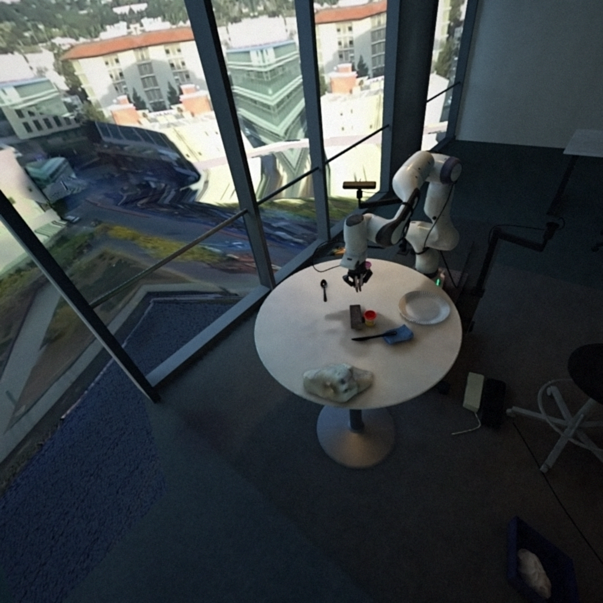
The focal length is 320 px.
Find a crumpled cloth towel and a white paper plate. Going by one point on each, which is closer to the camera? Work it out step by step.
Crumpled cloth towel: pixel (337, 377), depth ≈ 115.2 cm
White paper plate: pixel (427, 301), depth ≈ 147.4 cm
Compare the depths: 115.2 < 147.4
Closer: crumpled cloth towel
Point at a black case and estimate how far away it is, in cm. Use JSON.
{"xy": [493, 417], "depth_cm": 208.9}
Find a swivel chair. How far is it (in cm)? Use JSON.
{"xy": [583, 371], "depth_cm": 158.1}
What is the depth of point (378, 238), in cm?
120.2
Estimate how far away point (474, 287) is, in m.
1.779
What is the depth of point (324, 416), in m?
2.283
